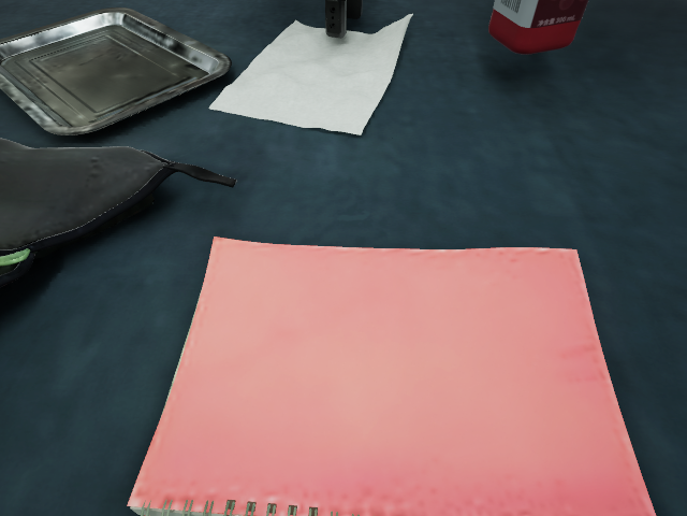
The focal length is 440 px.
the depth at the gray cloth pouch @ (3, 223)? A rough figure will do.
26 centimetres
Camera-to-white paper sheet @ (327, 92) range? A rough figure will do.
42 centimetres
Tell me whether the point at (578, 464) is closer to the camera than the steel tray @ (98, 72). Yes or no?
yes
Would you say the point at (440, 284) or the point at (578, 132) is farther from the camera?
the point at (578, 132)
If I'm looking through this camera, how far away is the point at (496, 275)? A rough figure will do.
25 centimetres
Next, the distance between the point at (496, 275) and the steel tray @ (98, 72). A rough figure will do.
45 centimetres
